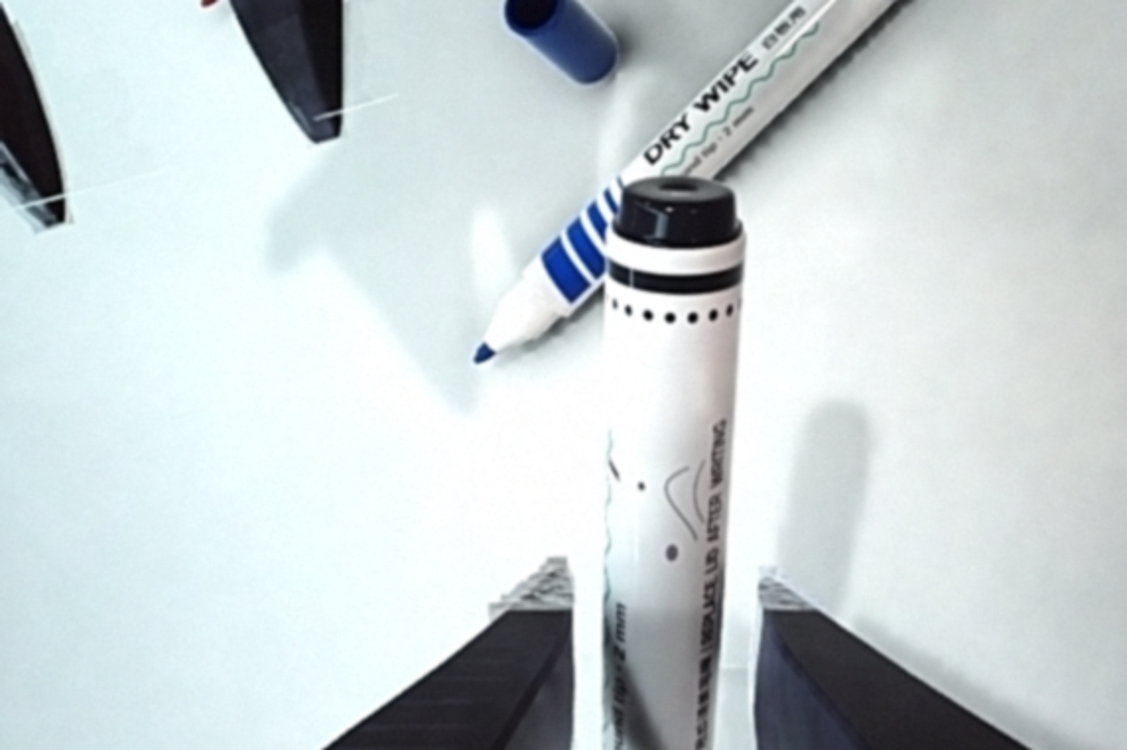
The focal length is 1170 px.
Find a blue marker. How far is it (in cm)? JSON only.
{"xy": [775, 81], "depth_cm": 24.9}
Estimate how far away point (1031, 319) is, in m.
0.23
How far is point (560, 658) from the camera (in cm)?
12.0
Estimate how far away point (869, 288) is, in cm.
24.7
